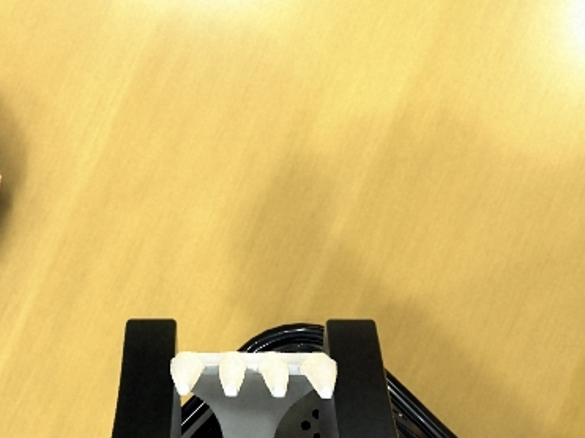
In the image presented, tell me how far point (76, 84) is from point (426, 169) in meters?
0.11

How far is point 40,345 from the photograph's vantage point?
0.29m

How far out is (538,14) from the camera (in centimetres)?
30.8

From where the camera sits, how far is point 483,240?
29.9cm

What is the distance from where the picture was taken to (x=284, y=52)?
0.30 meters

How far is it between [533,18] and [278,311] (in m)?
0.12

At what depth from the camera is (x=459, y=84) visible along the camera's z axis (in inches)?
12.00

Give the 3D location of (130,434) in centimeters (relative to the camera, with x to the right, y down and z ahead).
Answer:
(-2.0, 2.6, 12.4)

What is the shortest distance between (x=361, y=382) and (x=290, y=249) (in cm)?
16.5

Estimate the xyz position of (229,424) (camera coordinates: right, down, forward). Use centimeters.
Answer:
(-1.1, 3.4, 17.1)

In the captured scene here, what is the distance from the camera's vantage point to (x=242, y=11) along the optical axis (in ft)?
1.00

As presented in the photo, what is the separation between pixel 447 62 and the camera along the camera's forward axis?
30.6 centimetres

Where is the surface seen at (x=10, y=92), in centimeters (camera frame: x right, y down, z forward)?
(-8.4, -3.8, 30.2)

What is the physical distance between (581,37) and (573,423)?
0.11m

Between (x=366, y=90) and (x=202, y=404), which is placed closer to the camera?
(x=202, y=404)

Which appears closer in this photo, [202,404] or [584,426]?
[202,404]

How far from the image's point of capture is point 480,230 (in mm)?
299

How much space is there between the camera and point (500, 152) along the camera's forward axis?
0.30m

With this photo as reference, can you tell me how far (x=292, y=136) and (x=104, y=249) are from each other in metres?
0.06

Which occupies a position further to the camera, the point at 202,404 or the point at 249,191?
the point at 249,191

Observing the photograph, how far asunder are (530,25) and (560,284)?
77mm
